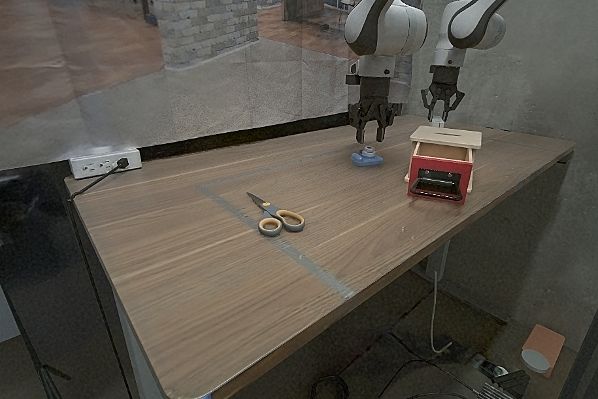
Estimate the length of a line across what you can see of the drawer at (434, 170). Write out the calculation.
Actual span ~ 11.3 cm
Edge pixels: (411, 167), (469, 176)
Span in pixels = sqrt((469 - 411)**2 + (176 - 167)**2) = 59 px
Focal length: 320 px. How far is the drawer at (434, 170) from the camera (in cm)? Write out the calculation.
Depth = focal length * actual span / span in pixels = 320 * 11.3 / 59 = 61.3 cm
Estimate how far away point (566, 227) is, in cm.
130.1
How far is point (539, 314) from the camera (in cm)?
145.6
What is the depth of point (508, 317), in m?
1.509
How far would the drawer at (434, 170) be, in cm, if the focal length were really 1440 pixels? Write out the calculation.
Depth = focal length * actual span / span in pixels = 1440 * 11.3 / 59 = 275.8 cm
